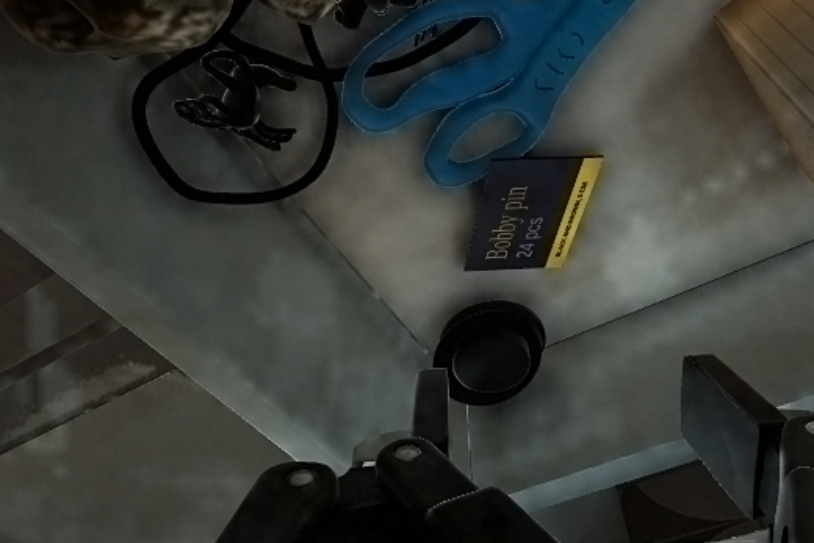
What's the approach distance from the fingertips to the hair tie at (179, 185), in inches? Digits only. 1.9
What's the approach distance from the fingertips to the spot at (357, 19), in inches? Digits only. 2.0
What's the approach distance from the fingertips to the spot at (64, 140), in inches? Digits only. 1.1
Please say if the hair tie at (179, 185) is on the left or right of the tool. left
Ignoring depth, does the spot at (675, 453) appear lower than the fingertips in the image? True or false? true
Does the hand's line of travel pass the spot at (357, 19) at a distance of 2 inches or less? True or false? false
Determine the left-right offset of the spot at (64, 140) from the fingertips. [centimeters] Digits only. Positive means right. -12.7
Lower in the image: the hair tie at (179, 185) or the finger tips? the finger tips
